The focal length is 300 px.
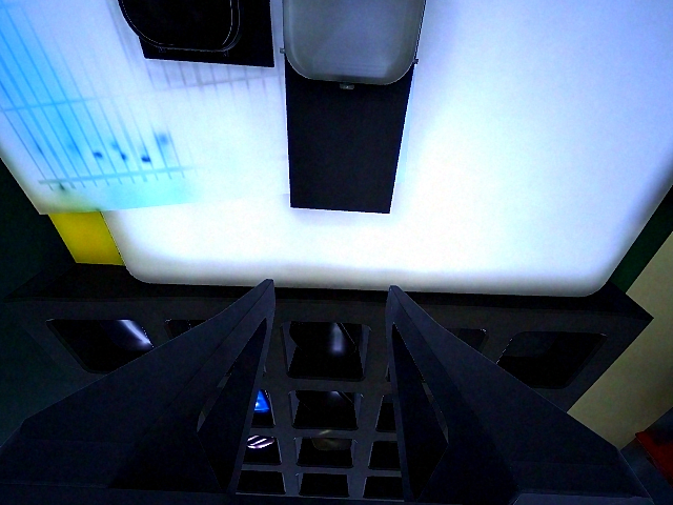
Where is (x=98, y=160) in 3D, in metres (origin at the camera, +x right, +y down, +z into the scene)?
(-0.117, -0.045, 0.145)

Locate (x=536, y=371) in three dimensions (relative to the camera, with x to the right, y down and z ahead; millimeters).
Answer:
(160, 95, 236)

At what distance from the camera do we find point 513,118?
13.2cm

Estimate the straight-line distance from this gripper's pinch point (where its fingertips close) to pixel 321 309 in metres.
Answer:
0.071

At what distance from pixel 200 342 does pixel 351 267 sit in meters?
0.121

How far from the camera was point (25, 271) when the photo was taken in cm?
22.9

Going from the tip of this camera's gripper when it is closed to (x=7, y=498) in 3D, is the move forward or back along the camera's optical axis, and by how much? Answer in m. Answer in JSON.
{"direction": "back", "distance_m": 0.082}

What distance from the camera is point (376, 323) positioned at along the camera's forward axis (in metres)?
0.190

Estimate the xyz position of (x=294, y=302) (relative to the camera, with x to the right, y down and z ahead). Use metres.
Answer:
(-0.025, 0.031, 0.182)

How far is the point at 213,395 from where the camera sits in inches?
10.78

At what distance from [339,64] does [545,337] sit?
244 millimetres

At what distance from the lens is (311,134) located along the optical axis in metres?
0.134

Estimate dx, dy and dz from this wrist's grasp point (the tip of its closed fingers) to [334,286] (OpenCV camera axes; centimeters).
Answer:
(0.1, 0.5, 7.2)

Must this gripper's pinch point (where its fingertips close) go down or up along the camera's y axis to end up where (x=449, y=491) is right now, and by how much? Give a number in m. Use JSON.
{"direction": "down", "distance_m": 0.030}

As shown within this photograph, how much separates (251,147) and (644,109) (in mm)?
174

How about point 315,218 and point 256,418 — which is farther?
point 256,418

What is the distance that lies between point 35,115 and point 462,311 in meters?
0.241

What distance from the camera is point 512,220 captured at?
0.160 metres

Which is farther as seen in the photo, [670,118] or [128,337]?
[128,337]

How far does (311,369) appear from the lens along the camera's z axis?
23.3 cm

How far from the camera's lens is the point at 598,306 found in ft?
0.603

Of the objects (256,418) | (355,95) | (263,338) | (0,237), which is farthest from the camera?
(256,418)

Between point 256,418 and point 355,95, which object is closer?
point 355,95

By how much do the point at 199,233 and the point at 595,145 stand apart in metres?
0.204

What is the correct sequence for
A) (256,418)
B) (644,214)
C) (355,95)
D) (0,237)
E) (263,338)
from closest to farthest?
(263,338)
(355,95)
(644,214)
(0,237)
(256,418)

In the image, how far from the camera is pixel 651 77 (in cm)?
12.2

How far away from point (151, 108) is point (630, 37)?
0.648 feet
